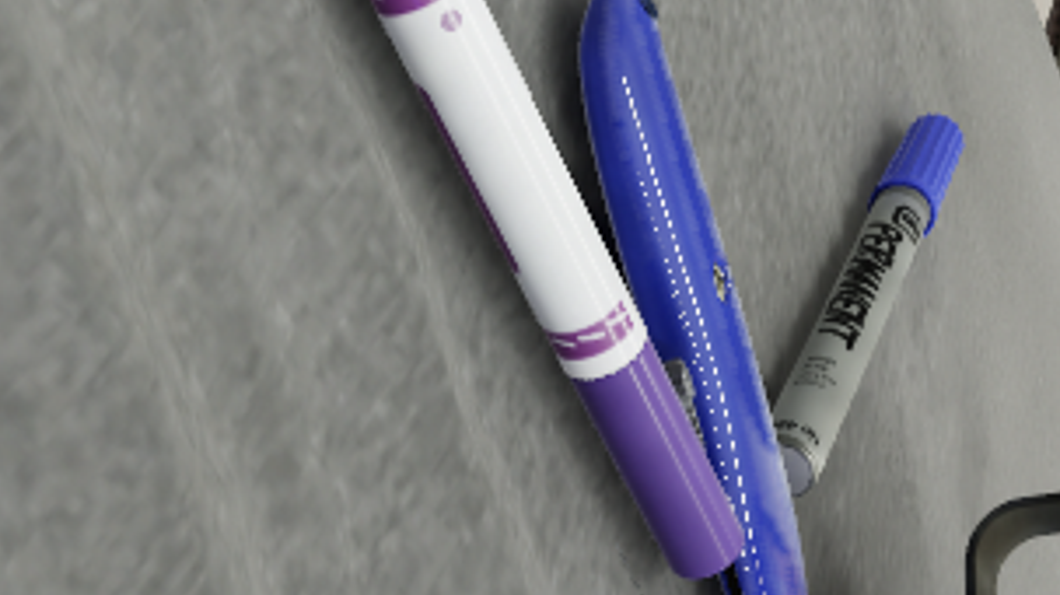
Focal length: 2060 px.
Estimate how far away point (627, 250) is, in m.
0.353
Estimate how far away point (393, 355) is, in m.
0.284
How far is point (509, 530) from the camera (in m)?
0.301
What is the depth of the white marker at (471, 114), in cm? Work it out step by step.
Actual size ≈ 1.5 cm
Edges: (437, 132), (527, 87)
Size in the image = √((527 - 437)² + (132 - 87)²) = 101 px
Depth = focal length × actual size / size in the image = 2060 × 1.5 / 101 = 30.6 cm
